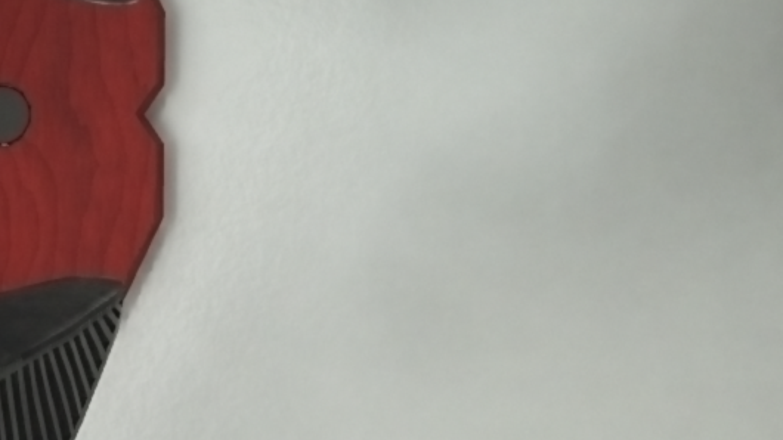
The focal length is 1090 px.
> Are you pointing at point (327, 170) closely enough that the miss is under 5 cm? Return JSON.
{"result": true}
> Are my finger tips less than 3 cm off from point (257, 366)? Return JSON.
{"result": false}
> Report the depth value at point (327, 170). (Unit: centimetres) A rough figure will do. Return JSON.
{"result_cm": 25}
